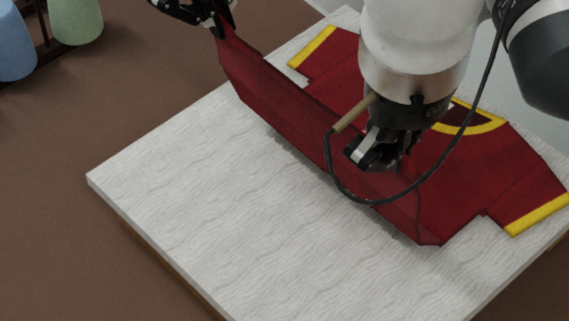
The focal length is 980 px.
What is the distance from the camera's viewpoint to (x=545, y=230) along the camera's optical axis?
3.745 feet

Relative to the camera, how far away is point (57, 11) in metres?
1.42

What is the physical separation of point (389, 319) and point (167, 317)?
0.29 metres

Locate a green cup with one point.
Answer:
[65, 9]

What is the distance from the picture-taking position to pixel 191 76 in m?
1.45

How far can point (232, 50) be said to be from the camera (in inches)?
42.55

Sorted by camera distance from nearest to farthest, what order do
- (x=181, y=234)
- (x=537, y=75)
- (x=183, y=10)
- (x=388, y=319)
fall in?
(x=537, y=75)
(x=183, y=10)
(x=388, y=319)
(x=181, y=234)

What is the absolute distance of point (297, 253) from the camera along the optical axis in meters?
1.12

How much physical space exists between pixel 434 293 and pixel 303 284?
146 millimetres

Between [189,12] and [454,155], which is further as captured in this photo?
[454,155]

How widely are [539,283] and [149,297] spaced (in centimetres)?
48.4

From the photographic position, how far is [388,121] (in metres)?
0.81

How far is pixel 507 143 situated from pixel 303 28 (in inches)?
16.84

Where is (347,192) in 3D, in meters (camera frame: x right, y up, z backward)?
(0.047, -0.024, -0.724)

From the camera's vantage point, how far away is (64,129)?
1.39 metres

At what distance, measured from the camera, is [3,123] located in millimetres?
1392

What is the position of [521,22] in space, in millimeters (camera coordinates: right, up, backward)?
(160, 93, -657)

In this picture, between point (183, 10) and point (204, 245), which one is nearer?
point (183, 10)
